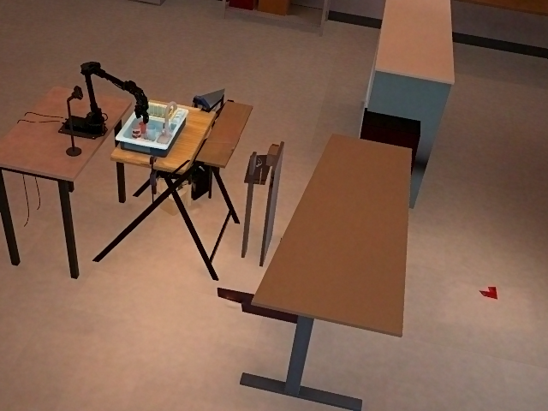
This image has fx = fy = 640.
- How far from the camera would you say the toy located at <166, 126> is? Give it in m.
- approximately 3.19 metres
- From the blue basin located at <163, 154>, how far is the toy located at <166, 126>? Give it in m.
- approximately 0.14 metres
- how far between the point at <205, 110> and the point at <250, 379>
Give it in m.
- approximately 1.49 metres
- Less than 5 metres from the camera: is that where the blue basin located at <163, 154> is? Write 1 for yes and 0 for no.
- 1
